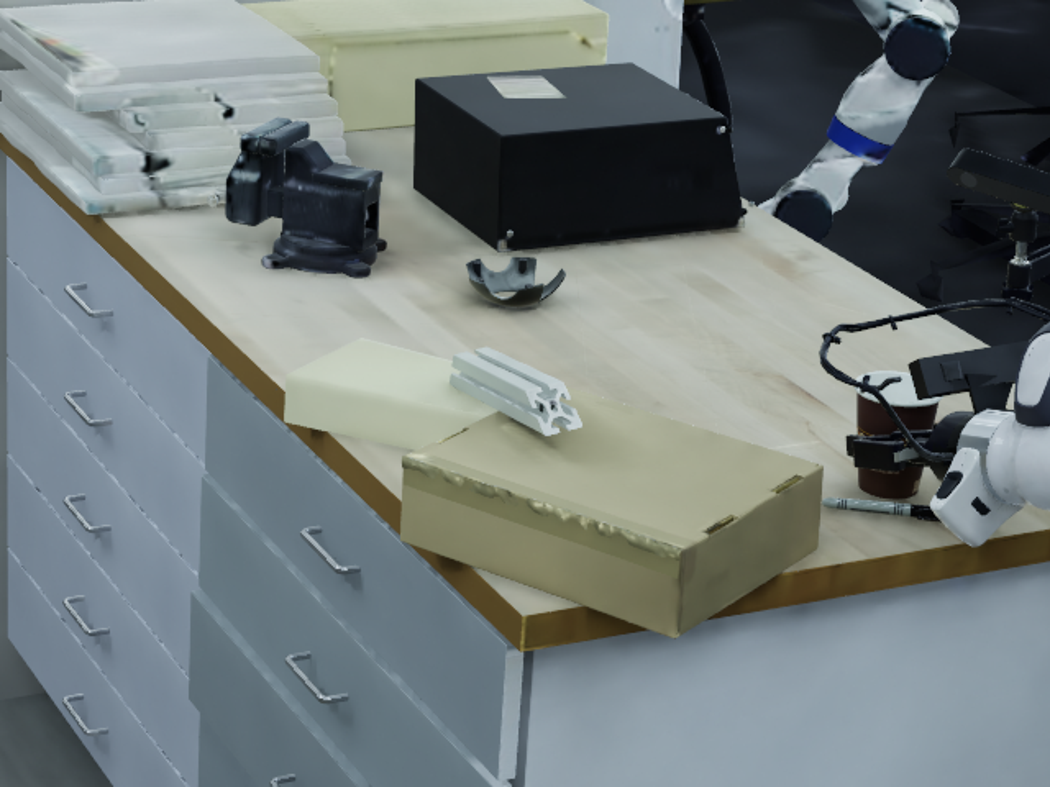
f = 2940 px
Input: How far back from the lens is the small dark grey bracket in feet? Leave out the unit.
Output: 11.1
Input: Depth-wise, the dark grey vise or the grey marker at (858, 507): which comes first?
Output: grey marker
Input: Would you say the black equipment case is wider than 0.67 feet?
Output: Yes
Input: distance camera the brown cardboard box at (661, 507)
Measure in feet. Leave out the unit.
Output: 8.6
